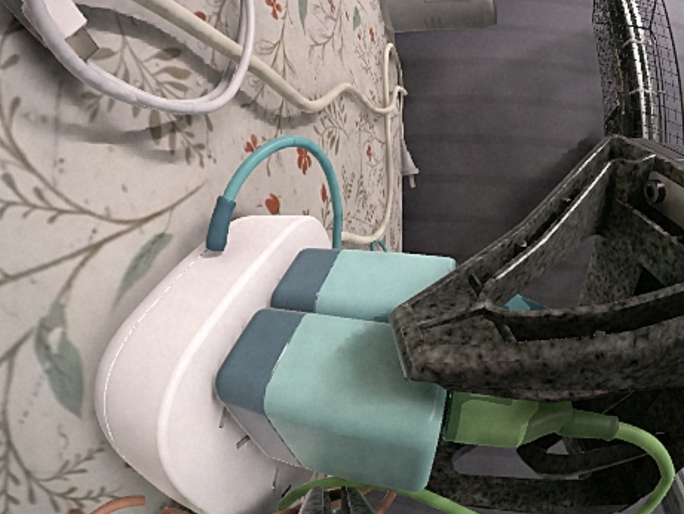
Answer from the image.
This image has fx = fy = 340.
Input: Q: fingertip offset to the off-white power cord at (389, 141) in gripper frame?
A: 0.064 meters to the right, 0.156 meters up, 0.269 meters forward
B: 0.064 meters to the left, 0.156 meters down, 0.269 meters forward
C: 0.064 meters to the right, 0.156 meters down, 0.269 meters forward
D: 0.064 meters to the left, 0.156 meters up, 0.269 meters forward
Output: A
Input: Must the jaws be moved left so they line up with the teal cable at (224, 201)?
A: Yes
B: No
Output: A
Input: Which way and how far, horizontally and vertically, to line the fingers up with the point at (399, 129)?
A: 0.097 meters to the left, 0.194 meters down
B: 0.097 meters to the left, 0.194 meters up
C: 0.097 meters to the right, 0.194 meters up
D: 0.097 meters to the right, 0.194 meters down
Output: C
